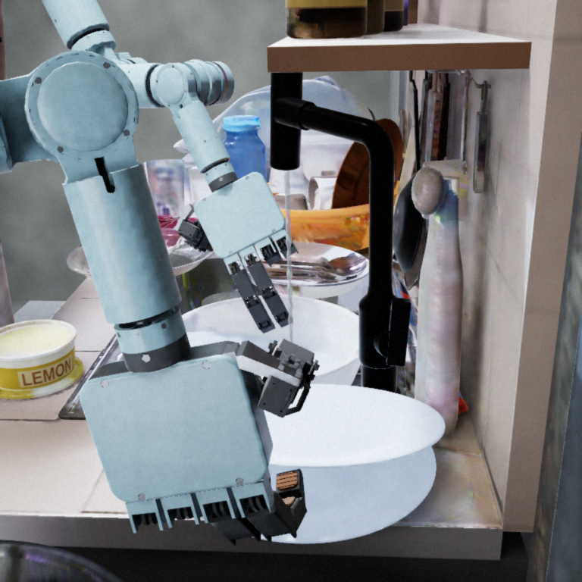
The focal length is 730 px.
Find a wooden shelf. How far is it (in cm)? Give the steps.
Pixel: (447, 46)
Endpoints: (266, 48), (531, 44)
Size in pixels = sqrt((531 - 266)^2 + (48 - 44)^2) = 265 px
Real size: about 20.0 cm
Depth = focal length * real size / size in pixels = 730 * 20.0 / 265 = 55.1 cm
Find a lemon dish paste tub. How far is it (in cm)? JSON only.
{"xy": [47, 343], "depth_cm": 88.9}
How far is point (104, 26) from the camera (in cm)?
122.0
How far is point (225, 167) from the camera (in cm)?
100.4
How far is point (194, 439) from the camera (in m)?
0.46
